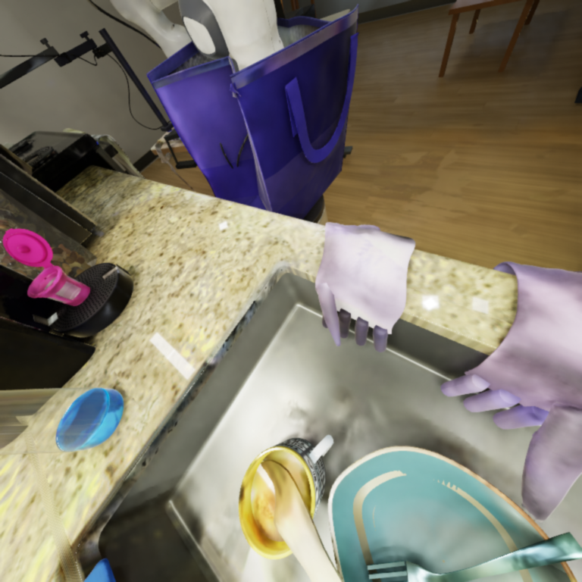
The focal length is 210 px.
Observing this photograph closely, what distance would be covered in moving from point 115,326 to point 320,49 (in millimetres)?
523

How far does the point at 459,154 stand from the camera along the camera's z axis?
1473mm

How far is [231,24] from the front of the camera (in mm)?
316

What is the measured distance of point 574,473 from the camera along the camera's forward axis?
160 millimetres

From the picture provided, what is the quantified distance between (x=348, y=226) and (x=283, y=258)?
0.345 feet

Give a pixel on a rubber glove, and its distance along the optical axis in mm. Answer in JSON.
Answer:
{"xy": [353, 267], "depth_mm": 251}

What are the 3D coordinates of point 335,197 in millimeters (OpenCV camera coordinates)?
(337, -712, 1608)

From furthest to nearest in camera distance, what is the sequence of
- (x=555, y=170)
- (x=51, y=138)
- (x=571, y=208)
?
(x=555, y=170)
(x=571, y=208)
(x=51, y=138)

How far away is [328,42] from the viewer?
1.047 feet

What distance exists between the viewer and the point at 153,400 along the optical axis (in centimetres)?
25.3

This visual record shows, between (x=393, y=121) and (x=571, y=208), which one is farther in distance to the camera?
(x=393, y=121)

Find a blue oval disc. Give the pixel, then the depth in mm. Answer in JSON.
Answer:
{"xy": [98, 409], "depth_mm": 233}

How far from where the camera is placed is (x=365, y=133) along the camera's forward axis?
1900 mm

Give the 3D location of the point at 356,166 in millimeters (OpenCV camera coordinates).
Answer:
(532, -1012, 1716)

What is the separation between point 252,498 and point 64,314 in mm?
376

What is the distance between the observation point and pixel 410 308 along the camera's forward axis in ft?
0.734

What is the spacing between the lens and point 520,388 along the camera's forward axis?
0.196 metres

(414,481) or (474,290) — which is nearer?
(474,290)

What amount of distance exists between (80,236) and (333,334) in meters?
0.558
